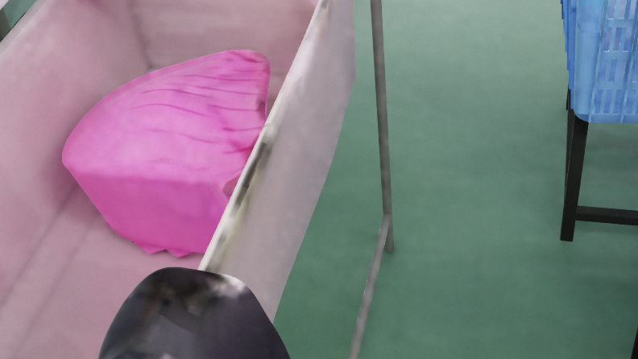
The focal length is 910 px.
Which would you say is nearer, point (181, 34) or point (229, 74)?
point (229, 74)

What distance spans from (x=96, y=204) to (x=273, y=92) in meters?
0.391

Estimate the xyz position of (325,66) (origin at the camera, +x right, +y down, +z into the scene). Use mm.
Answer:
(9, -149, 1193)

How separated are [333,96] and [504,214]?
0.701 meters

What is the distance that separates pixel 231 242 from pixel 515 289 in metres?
0.941

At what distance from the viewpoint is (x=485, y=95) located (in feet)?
7.021

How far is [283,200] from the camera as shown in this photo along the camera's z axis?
1.055 meters

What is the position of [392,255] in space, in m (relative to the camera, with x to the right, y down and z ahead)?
(0.144, 0.149, 1.777)

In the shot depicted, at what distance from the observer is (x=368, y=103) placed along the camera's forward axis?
2151 millimetres

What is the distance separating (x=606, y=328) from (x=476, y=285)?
0.788 feet

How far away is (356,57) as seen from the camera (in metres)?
2.299

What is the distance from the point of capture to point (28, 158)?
1.235 metres

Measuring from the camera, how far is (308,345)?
162.6 centimetres

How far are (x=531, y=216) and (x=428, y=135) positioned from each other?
331 mm

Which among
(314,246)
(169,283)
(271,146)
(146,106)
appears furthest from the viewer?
(314,246)

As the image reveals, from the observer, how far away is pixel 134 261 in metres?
1.263

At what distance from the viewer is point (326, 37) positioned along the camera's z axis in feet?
3.883

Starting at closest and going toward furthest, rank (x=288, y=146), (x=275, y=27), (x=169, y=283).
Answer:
1. (x=169, y=283)
2. (x=288, y=146)
3. (x=275, y=27)

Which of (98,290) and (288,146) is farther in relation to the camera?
(98,290)

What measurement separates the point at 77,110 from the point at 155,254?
261 mm

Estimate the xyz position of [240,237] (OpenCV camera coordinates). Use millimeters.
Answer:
(-79, 58, 905)

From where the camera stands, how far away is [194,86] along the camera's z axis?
120.3 cm

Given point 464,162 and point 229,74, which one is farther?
point 464,162
